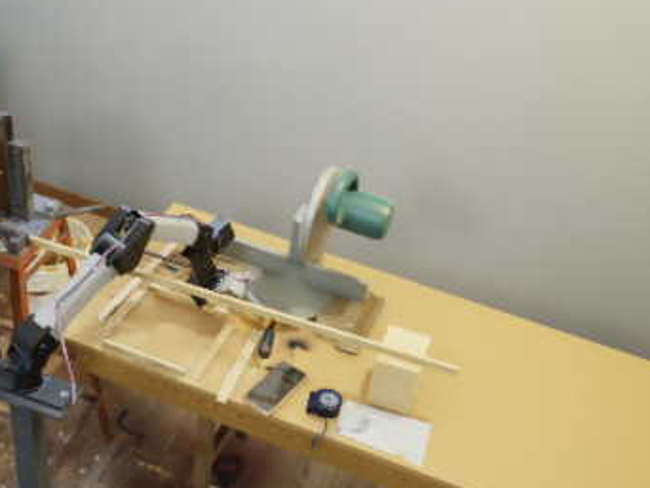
Quick one: depth of the dark blue tape measure at (x=318, y=401)?
=> around 7.5 ft
Camera distance of the long pale wood strip at (x=229, y=300)?
=> around 7.7 ft
Can you measure the dark blue tape measure at (x=318, y=401) to pixel (x=462, y=14)?
=> around 4.7 ft
